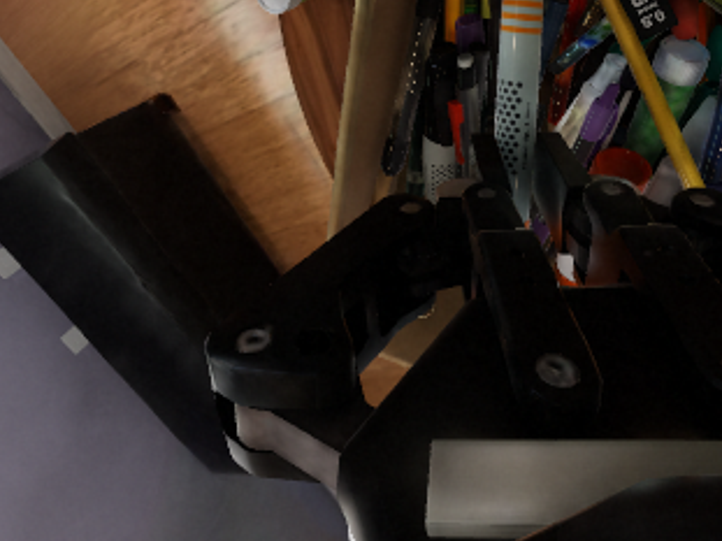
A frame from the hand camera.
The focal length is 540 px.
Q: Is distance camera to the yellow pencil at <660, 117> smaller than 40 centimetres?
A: Yes.
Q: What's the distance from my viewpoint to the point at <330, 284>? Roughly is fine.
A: 10 centimetres.
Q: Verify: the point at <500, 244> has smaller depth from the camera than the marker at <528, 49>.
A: Yes.
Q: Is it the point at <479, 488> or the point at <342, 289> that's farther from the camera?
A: The point at <342, 289>.
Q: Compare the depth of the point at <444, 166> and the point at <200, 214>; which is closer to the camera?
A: The point at <444, 166>.
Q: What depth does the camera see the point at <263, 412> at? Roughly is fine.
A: 9 centimetres.
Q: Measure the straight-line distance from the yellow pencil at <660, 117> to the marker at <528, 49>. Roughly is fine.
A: 10 centimetres.
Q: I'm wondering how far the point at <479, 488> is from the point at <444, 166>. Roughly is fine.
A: 21 centimetres.
